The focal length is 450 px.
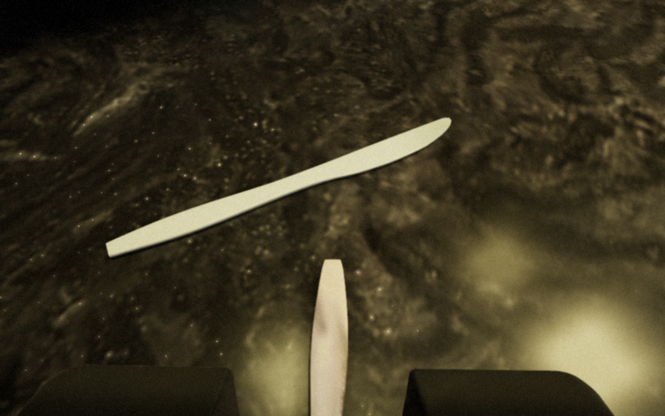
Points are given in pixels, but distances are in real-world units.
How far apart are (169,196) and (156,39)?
132 mm

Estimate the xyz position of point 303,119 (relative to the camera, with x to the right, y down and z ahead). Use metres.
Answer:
(-0.016, -0.050, 0.256)

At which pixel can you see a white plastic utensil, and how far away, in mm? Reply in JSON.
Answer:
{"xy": [185, 225], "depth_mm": 209}

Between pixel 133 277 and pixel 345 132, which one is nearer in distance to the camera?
pixel 133 277

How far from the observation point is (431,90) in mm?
273

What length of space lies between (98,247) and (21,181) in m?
0.06

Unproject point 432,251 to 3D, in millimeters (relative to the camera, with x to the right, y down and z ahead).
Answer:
(46, 20, 209)

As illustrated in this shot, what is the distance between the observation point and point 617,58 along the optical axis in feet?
0.97

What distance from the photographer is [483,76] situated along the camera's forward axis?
11.08 inches

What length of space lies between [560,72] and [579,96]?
2.3 cm

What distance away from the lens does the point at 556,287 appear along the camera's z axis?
20.0cm

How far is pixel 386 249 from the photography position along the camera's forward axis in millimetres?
209

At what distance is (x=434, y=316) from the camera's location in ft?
0.63

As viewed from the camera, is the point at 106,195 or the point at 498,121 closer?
the point at 106,195

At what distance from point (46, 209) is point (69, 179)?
19mm

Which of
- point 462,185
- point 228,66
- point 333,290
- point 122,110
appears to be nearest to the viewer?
point 333,290

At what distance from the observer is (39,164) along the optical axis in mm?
233

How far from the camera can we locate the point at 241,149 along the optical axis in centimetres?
24.2
